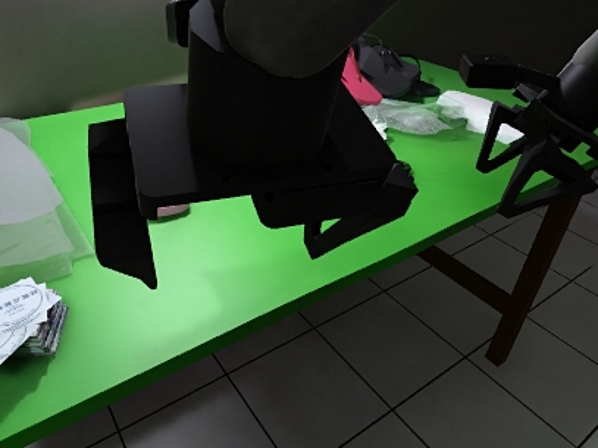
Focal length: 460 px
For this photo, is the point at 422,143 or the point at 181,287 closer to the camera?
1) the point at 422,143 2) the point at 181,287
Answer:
2) the point at 181,287
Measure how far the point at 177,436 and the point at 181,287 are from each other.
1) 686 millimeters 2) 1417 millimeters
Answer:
1) 686 millimeters
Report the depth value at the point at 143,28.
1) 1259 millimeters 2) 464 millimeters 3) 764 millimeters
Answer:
3) 764 millimeters
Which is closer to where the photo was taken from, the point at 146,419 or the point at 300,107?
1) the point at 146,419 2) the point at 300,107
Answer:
2) the point at 300,107
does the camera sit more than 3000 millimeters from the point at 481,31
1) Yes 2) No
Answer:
2) No
